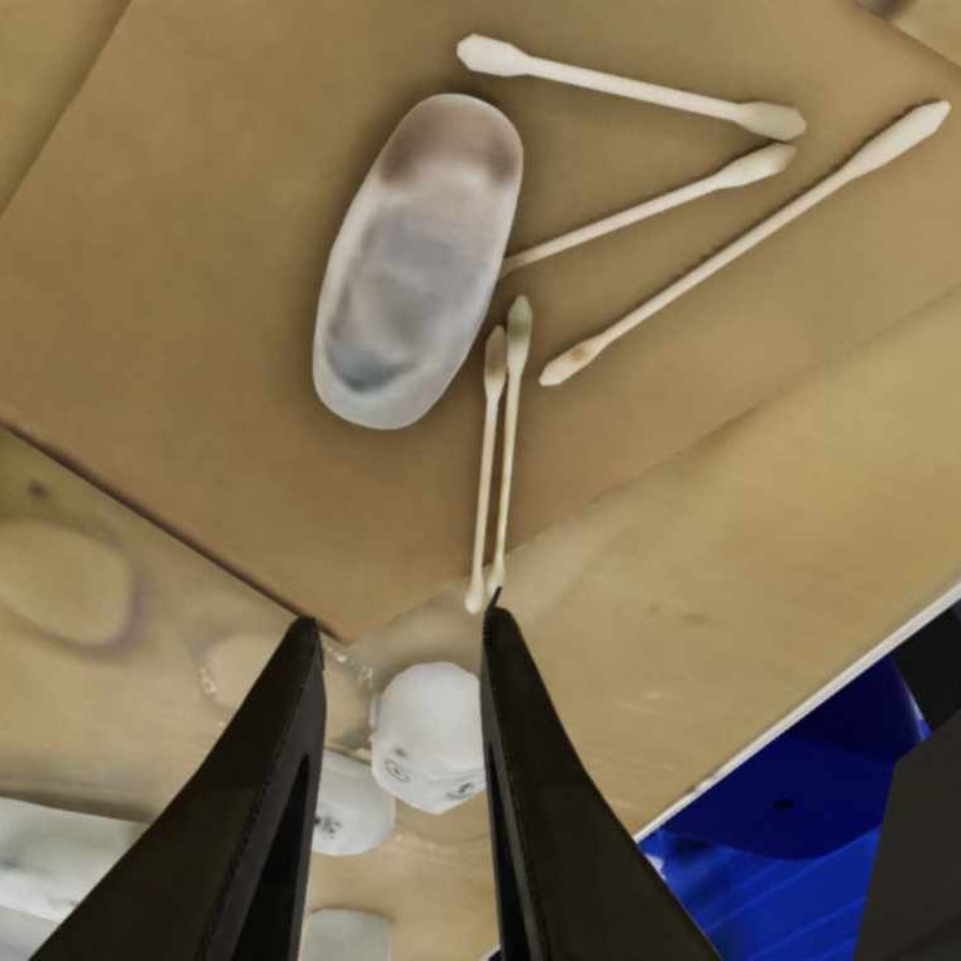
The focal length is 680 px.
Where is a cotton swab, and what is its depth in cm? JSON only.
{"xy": [518, 353], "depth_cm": 13.6}
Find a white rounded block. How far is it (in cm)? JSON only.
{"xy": [413, 716], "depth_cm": 21.2}
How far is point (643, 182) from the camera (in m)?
0.118
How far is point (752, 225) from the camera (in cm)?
12.1
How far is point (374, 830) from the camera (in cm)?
26.1
